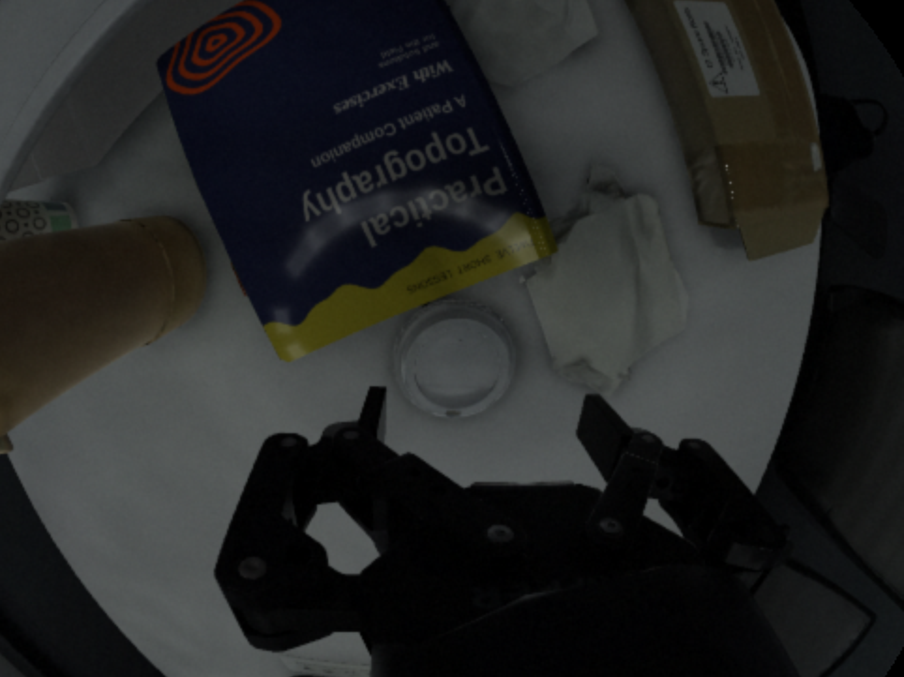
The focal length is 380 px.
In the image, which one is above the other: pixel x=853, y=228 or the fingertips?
pixel x=853, y=228
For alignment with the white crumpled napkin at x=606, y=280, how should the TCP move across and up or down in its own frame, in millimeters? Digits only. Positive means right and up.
+103, +43
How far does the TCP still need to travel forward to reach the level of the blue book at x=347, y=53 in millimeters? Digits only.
66
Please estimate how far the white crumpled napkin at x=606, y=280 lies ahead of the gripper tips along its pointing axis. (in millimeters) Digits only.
95
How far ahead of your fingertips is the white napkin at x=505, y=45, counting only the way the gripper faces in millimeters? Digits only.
106
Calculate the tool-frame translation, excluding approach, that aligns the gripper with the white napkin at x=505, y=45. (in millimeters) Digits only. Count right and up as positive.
+30, +210
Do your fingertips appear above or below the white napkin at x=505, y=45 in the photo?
below
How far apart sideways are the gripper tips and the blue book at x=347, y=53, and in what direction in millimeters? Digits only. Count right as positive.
-70
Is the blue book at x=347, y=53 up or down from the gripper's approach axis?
up
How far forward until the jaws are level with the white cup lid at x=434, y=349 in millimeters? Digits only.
93
